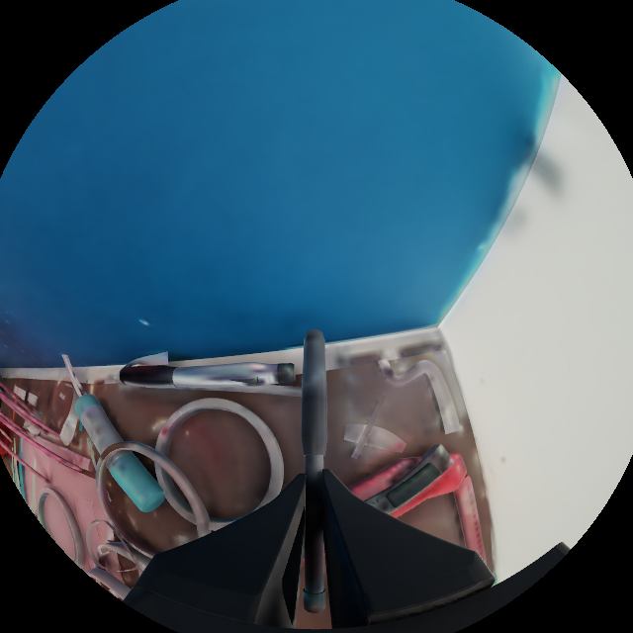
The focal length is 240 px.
Current distance from fingertips to the box cutter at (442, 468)?
8.0 centimetres
Quick one: fingertip distance to the tape ring at (182, 416)?
10.4 centimetres
Is the gripper lined up with the marker at (244, 369) to within 4.3 centimetres? (yes/no)
No
Work out how far the gripper fingertips are from the glue stick at (98, 416).
17.0 centimetres
